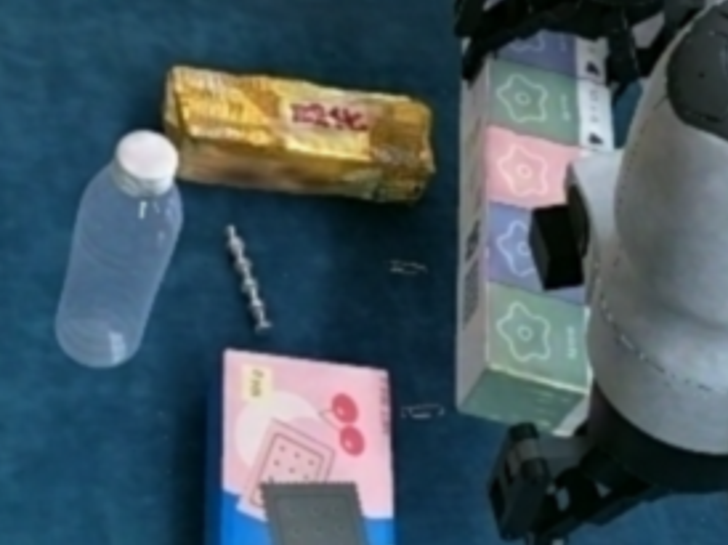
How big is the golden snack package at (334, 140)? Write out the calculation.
True size ≈ 17.6 cm
Edges: (162, 121), (432, 152)
Apparent size = √((432 - 162)² + (152 - 121)²) = 272 px
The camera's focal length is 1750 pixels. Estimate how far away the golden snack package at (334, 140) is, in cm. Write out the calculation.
Distance = focal length · true size / apparent size = 1750 · 17.6 / 272 = 113.2 cm
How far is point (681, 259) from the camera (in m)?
0.57
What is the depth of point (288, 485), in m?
0.95
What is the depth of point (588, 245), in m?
0.69
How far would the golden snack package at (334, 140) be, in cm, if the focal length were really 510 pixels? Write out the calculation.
Distance = focal length · true size / apparent size = 510 · 17.6 / 272 = 33.0 cm
